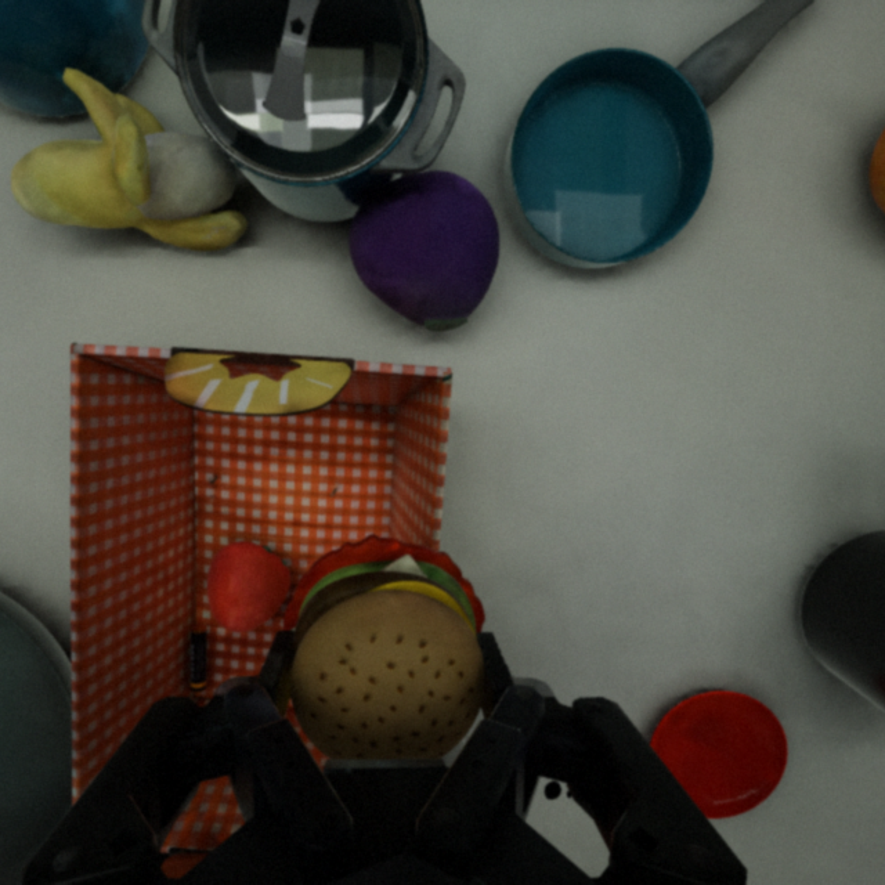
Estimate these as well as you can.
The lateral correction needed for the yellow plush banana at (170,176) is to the left.
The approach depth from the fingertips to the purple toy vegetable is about three inches.
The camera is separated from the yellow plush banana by eleven inches.
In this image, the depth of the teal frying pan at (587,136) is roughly thirteen inches.
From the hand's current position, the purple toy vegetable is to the right.
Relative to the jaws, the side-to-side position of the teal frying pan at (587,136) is five inches right.
